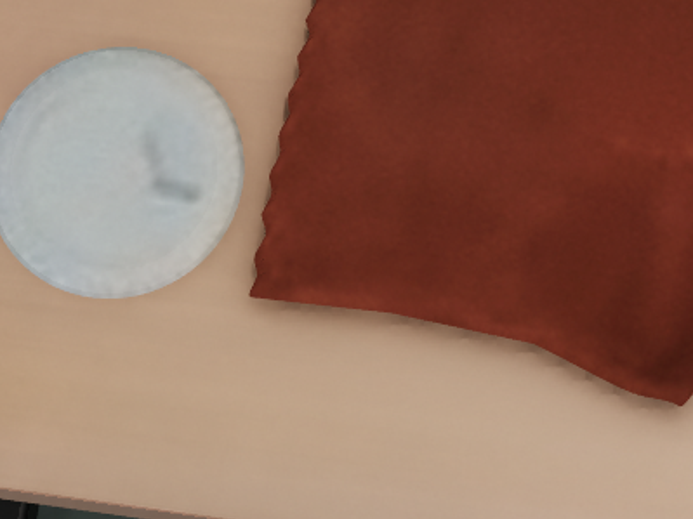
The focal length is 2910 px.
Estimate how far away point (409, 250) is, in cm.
85.9
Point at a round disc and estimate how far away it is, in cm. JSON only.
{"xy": [160, 177], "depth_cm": 87.8}
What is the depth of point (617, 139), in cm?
86.3
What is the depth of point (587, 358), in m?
0.84
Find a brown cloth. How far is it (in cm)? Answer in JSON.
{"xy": [608, 70], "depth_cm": 87.0}
